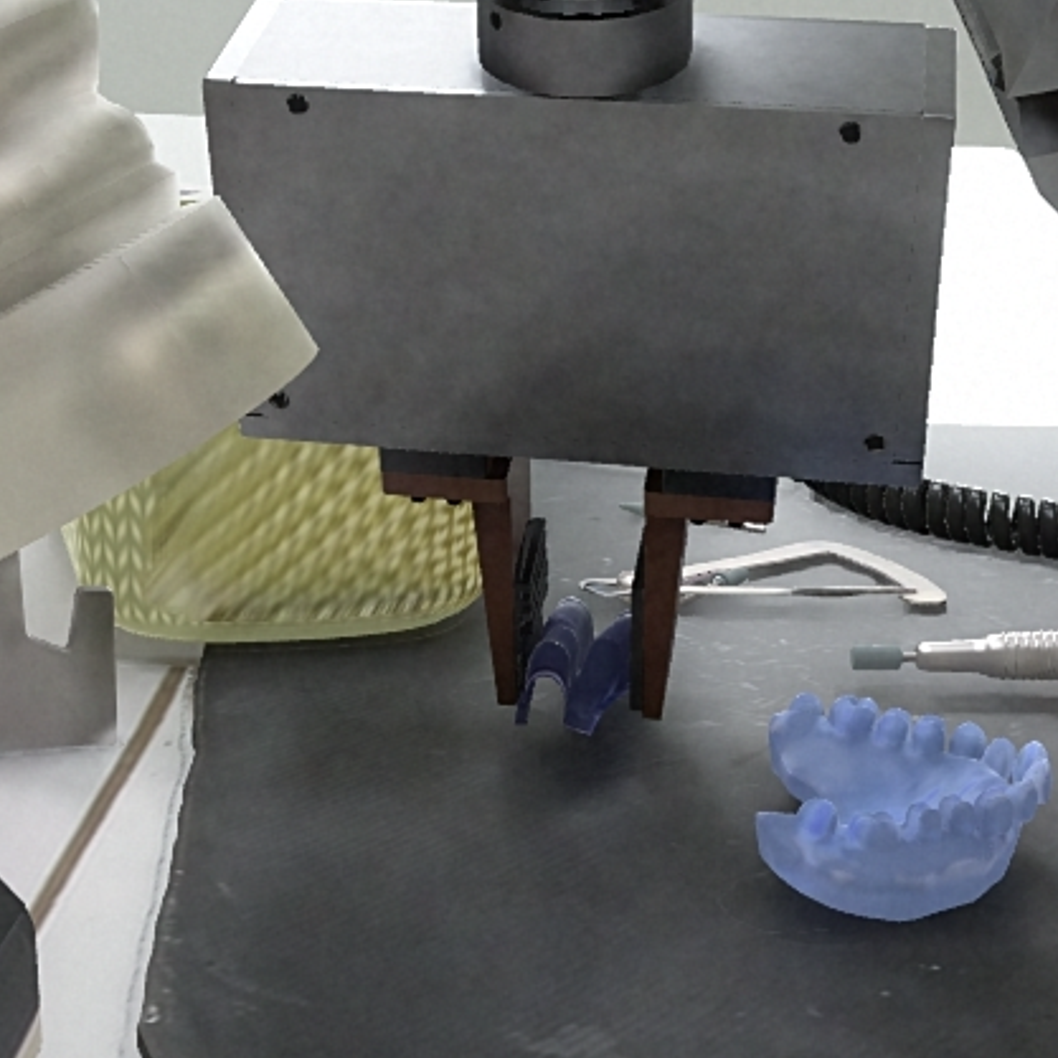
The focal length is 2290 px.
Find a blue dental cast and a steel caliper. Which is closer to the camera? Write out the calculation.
Blue dental cast: pixel (937, 835), depth ~ 44.4 cm
Steel caliper: pixel (808, 549), depth ~ 68.6 cm
Comparison: 44.4 < 68.6
Closer to the camera: blue dental cast
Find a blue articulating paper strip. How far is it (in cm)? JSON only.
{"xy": [572, 650], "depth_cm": 52.3}
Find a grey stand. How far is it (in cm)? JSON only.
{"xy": [21, 676], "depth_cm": 52.1}
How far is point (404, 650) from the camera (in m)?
0.593
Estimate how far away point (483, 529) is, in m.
0.501
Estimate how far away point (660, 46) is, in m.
0.432
